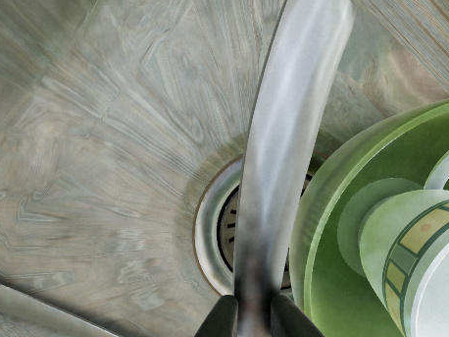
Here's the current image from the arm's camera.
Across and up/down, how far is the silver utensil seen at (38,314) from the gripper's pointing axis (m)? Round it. left: 0.12, then down: 0.07
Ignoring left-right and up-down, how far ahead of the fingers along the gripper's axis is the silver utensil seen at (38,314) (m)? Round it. 0.07
